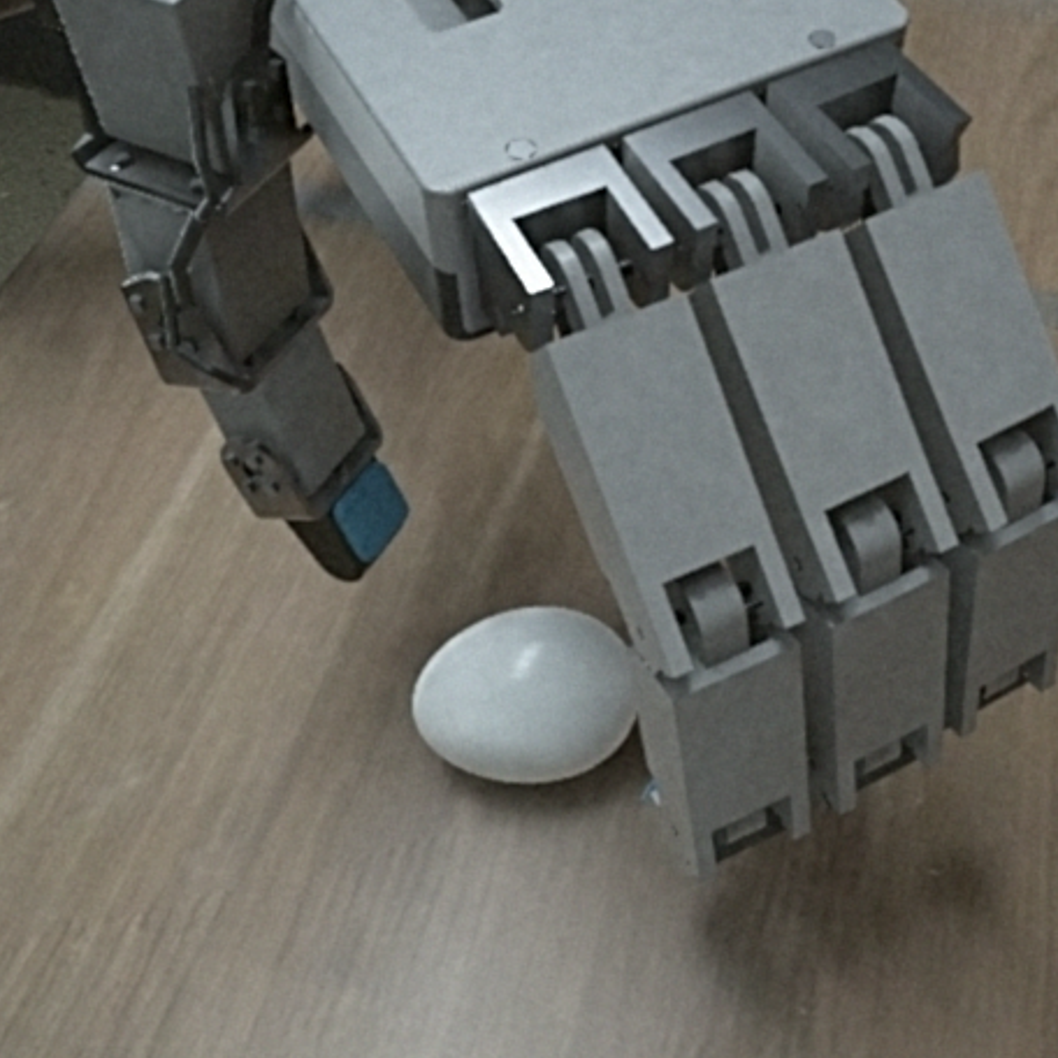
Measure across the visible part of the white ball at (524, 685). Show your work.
Actual size ≈ 4.6 cm
Endpoints: (524, 607), (524, 781)
Apparent size = 781 − 607 = 174 px
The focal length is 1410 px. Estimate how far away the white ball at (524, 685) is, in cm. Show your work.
Depth = focal length × actual size / apparent size = 1410 × 4.6 / 174 = 37.3 cm
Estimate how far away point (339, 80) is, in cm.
26.1
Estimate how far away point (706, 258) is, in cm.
24.5
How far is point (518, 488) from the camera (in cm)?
45.6
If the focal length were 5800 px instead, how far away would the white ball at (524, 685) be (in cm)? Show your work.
Depth = focal length × actual size / apparent size = 5800 × 4.6 / 174 = 153.3 cm
